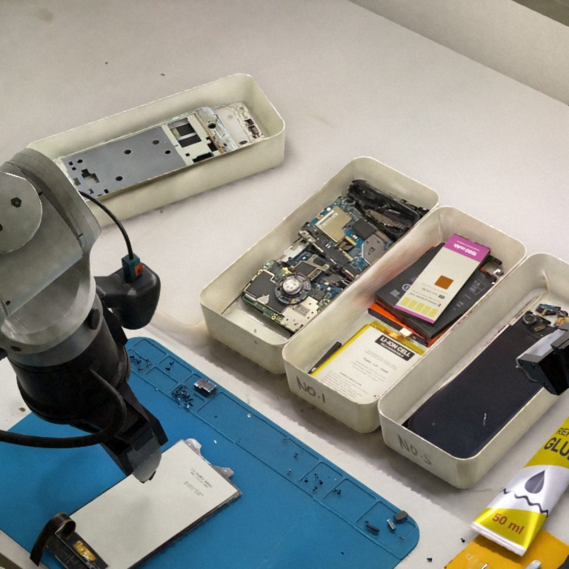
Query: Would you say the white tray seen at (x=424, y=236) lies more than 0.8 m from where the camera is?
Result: yes
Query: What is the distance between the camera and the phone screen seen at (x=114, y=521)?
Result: Roughly 1.52 m.
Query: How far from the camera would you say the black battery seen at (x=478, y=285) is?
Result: The camera is 1.65 m from the black battery seen at (x=478, y=285).
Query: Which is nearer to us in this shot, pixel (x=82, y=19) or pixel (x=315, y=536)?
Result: It looks like pixel (x=315, y=536) is nearer.
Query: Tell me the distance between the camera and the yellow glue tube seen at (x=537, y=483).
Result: About 1.51 m.
